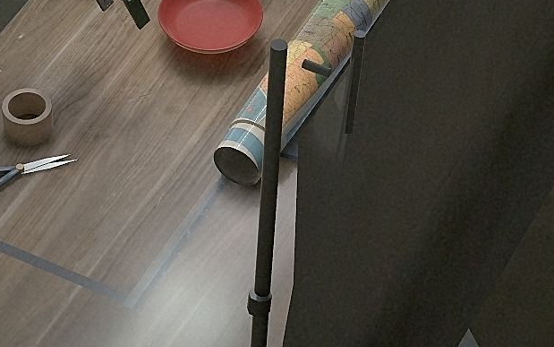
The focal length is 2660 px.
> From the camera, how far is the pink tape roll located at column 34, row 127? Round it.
4.2 meters.
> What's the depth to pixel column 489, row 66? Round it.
4.1 meters.
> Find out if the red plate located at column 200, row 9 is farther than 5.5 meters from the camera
No.
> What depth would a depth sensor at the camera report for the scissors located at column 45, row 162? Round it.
4.2 meters.
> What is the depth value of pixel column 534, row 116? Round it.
4.5 meters.
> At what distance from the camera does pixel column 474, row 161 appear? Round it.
4.2 meters.
